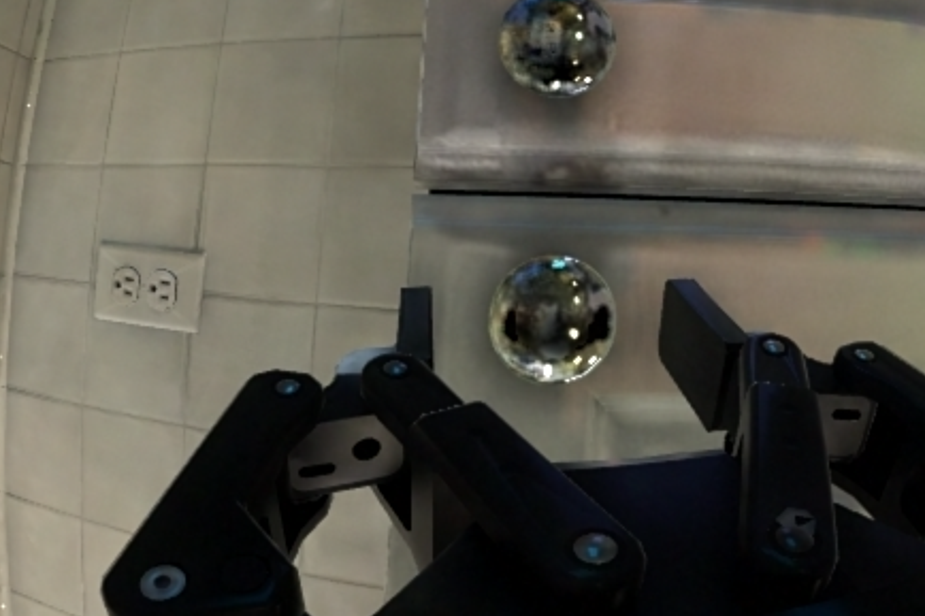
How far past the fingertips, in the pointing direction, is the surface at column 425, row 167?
Approx. 52 mm
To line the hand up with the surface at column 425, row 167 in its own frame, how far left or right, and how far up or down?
Left by 29 mm, up by 26 mm
